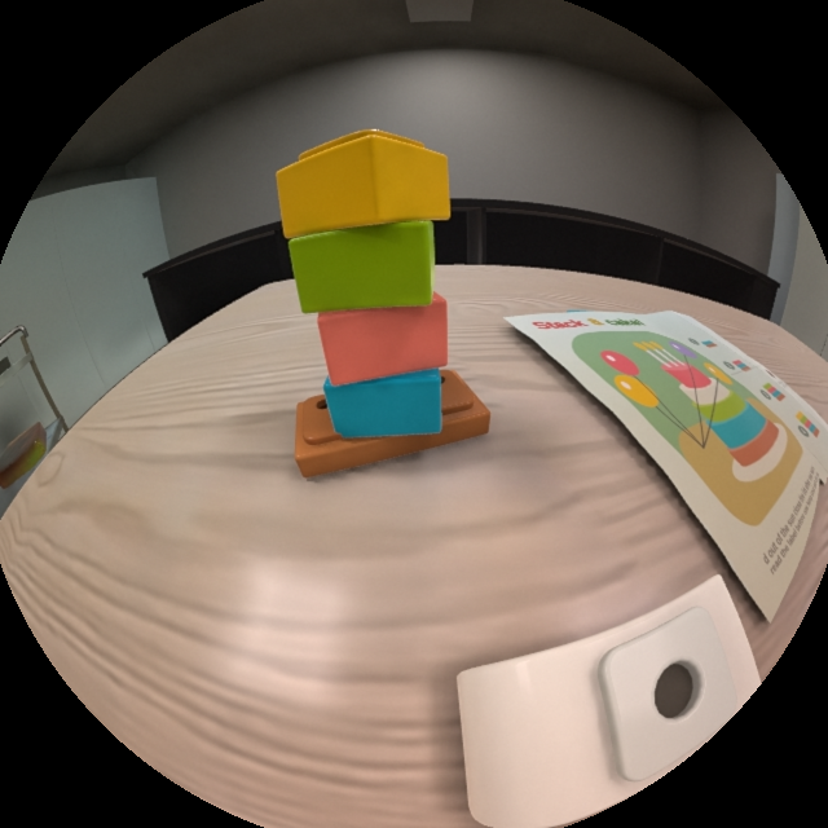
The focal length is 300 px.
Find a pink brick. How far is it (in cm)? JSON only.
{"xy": [348, 356], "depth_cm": 7.3}
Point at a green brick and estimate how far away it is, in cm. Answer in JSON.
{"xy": [374, 252], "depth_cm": 5.8}
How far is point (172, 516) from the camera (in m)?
0.08
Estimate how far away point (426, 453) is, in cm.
9.8
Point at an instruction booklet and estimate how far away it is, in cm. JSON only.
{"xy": [718, 410], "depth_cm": 9.2}
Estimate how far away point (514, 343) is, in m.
0.16
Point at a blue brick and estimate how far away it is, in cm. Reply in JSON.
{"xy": [374, 417], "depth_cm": 8.5}
